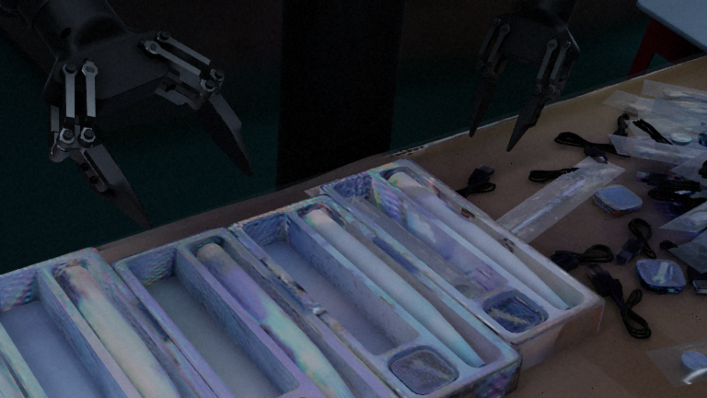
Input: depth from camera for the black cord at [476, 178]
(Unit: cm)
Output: 100.3 centimetres
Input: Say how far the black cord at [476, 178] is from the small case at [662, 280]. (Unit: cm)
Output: 21.5 centimetres
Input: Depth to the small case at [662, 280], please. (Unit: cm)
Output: 88.0 centimetres
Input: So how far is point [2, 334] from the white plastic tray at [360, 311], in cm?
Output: 28.0 centimetres
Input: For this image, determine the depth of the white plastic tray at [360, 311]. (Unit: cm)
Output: 82.5 centimetres
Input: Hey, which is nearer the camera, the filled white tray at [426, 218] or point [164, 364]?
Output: Point [164, 364]
